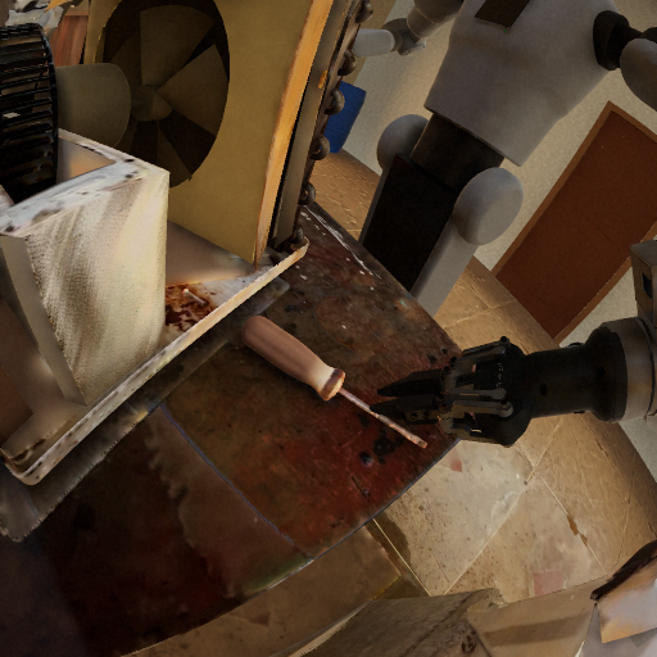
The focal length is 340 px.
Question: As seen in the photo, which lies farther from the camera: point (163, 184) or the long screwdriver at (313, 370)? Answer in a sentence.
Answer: The long screwdriver at (313, 370), it's more distant.

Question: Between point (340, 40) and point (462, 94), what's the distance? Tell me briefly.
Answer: About 299 mm apart.

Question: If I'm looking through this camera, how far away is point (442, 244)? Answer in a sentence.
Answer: Point (442, 244) sits about 531 mm away.

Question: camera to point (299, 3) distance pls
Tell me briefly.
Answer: Roughly 151 mm from the viewpoint.

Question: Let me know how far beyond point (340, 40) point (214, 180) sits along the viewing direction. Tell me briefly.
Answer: Around 65 mm, I think.

